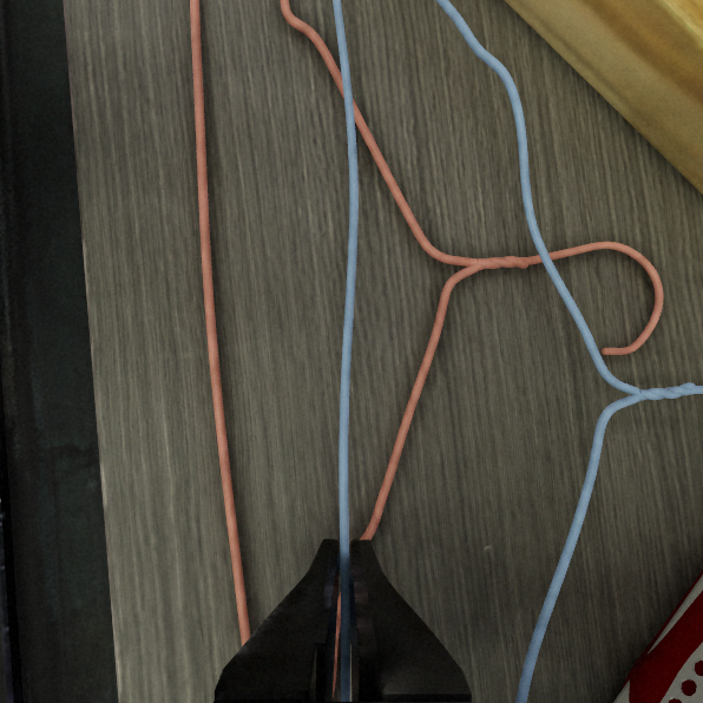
Find the distance between the thin pink hanger at (211,339) and the camera. (Unit: centimeters)
roughly 20.9 centimetres
I'm trying to tell which is farther from the camera, point (642,183) or the blue wire hanger at (483,54).
point (642,183)
Of point (357,605) and point (79,1), which is a longer way from the camera?
point (79,1)
How much is the distance from point (361,182) to the thin pink hanger at (211,339)? (Unit: centimeters)
roughly 10.4 centimetres
What's the camera depth reading for the red garment at (667,662)? (Unit: centimeters)
roughly 21.1 centimetres
What depth does the camera see point (255,602) at? (Unit: centimeters)
roughly 21.0 centimetres
How far off is point (255,602) from the blue wire hanger at (483,54)? (Unit: centimeters)
roughly 25.5 centimetres
